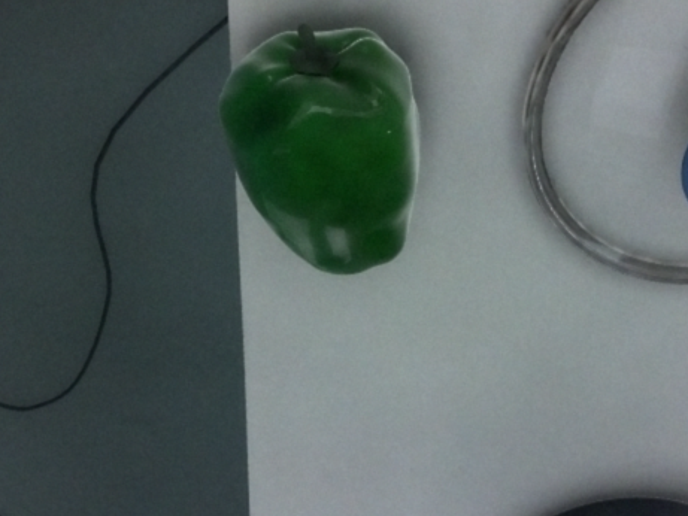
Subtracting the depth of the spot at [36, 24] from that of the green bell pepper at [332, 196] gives -816 millimetres.
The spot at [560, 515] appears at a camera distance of 519 millimetres.
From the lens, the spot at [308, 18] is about 369 millimetres away.
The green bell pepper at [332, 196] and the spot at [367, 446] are 209 millimetres apart.
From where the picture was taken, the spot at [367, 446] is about 500 millimetres away.
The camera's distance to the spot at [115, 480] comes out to 1599 millimetres.
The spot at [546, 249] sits 427 millimetres from the camera.
